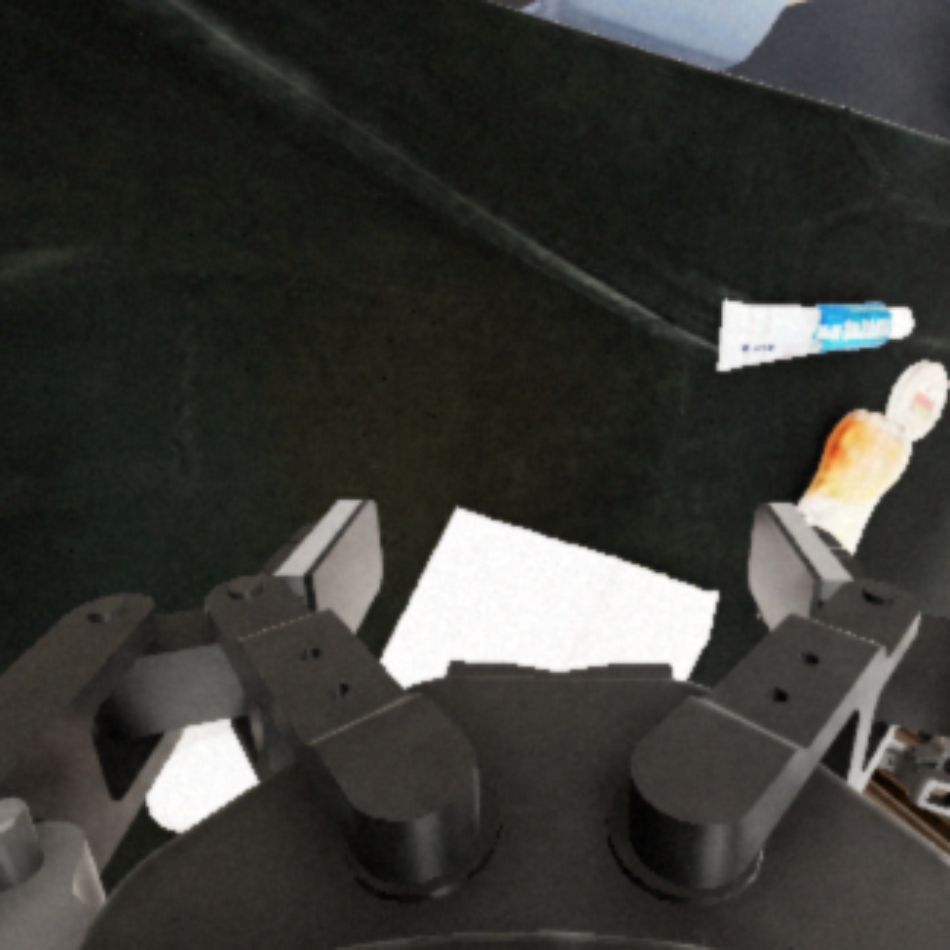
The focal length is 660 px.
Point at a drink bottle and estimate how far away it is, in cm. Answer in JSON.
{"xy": [881, 451], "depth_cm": 55.8}
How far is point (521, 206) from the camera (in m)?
0.380
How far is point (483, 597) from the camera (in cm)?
45.9
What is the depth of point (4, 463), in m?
0.294
